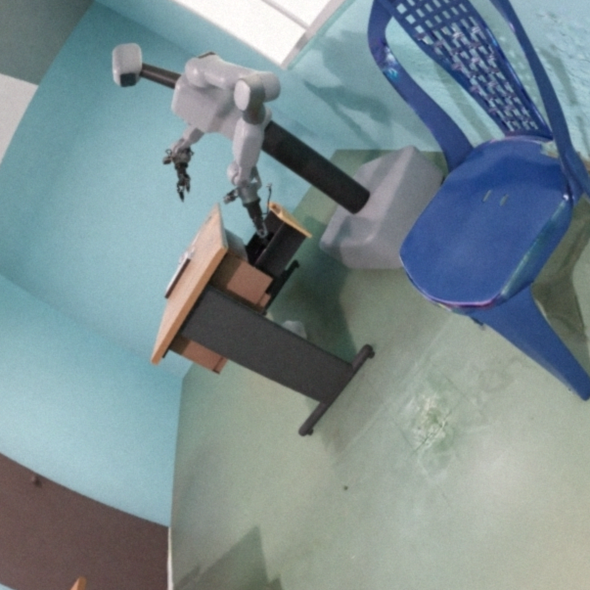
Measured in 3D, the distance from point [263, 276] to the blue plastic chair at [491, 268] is 83.6 centimetres.
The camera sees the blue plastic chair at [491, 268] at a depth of 59.3 centimetres.
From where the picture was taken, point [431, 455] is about 96.8 centimetres away.
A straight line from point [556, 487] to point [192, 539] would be 198.8 centimetres long.
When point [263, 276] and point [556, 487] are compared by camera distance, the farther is point [263, 276].
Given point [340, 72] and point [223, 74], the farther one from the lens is point [340, 72].
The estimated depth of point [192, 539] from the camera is 185.7 centimetres.
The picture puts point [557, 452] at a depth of 65.6 centimetres.
